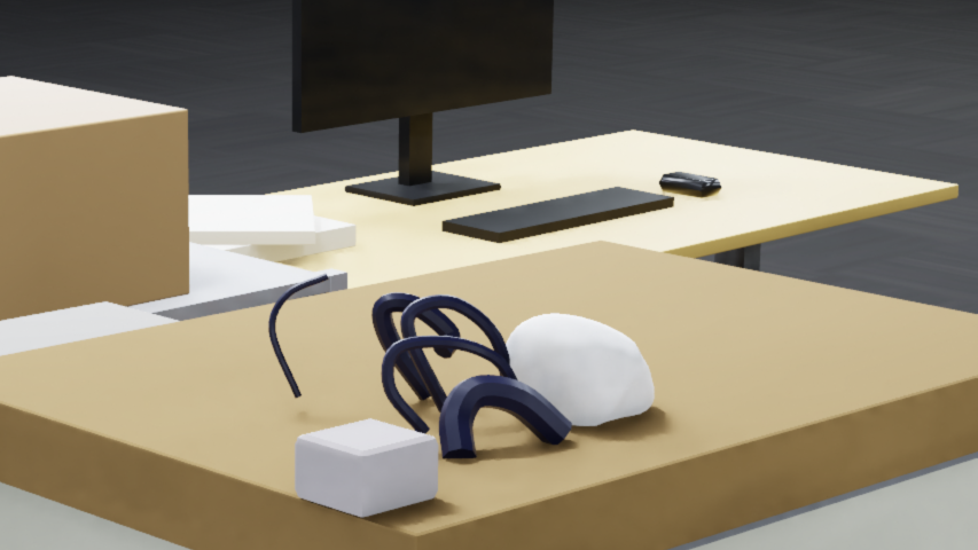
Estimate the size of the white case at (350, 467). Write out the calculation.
Physical span ≈ 5.5 cm
Opposite edges: (294, 467), (437, 467)
Span in the image = 437 - 294 = 143 px
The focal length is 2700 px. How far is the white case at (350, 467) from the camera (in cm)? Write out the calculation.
Distance = focal length × physical span / span in the image = 2700 × 5.5 / 143 = 103.8 cm
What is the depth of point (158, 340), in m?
1.284
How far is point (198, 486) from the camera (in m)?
1.078
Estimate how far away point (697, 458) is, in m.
1.098
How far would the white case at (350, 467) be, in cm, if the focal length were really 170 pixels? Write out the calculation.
Distance = focal length × physical span / span in the image = 170 × 5.5 / 143 = 6.5 cm
